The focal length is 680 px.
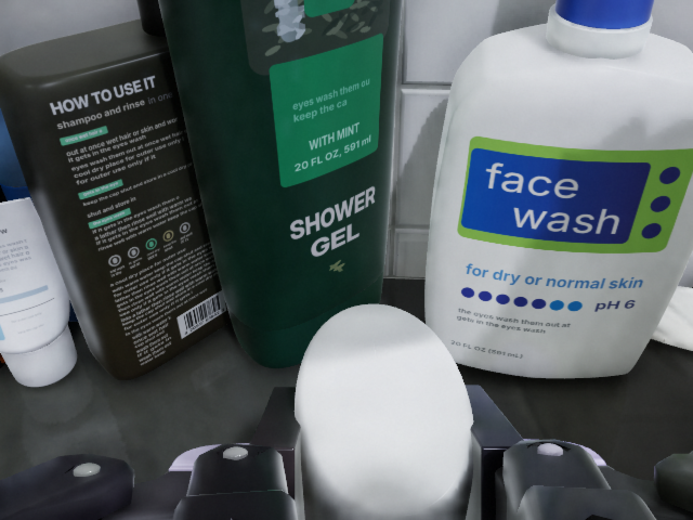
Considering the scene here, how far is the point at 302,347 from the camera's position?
298mm

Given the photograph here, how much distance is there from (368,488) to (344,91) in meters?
0.159

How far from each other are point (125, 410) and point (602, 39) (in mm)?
233

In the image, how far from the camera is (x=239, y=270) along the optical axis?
0.865 feet

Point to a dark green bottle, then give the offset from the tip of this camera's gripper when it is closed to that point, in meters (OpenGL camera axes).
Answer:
(313,182), offset (-0.018, 0.063, -0.108)

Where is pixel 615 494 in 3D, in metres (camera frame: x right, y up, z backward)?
(0.027, -0.023, -0.067)

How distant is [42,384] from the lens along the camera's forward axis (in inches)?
11.74

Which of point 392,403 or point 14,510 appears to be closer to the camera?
point 14,510

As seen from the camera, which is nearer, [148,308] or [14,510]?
[14,510]

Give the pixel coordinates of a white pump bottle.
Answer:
(547, 133)

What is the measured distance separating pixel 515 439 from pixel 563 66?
5.92 inches

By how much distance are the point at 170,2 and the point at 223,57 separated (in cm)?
2.2

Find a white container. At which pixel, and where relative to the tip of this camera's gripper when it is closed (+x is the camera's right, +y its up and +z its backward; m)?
(417, 415), offset (0.005, 0.010, 0.026)

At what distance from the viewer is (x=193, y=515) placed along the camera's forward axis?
6.3 cm

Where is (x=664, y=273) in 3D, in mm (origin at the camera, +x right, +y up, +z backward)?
(121, -5, -258)

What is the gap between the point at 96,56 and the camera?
9.16 inches

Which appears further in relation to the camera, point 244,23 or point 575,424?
point 575,424

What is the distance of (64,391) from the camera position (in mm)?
299

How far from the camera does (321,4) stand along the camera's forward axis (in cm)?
20.6

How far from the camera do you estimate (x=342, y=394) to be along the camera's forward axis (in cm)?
11.5
